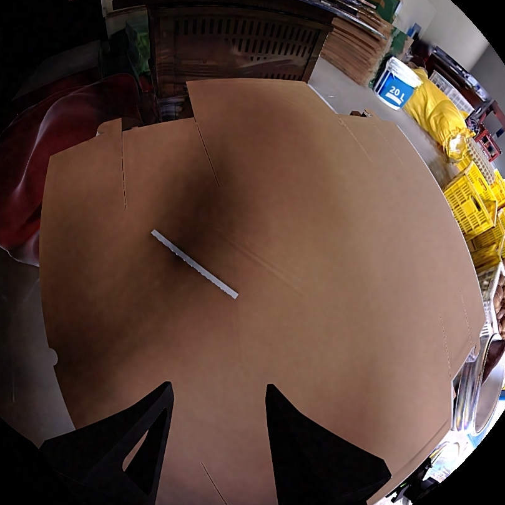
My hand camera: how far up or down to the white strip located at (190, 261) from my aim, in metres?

0.035m up.

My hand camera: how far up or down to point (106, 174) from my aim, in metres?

0.145m up.

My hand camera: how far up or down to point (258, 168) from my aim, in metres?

0.149m up.

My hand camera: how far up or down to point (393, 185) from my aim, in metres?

0.147m up.

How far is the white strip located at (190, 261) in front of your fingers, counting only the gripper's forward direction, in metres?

Around 0.148m.

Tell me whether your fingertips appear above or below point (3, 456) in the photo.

Above.

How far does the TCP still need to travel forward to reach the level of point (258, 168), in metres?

Around 0.230m.

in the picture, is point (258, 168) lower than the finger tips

No.

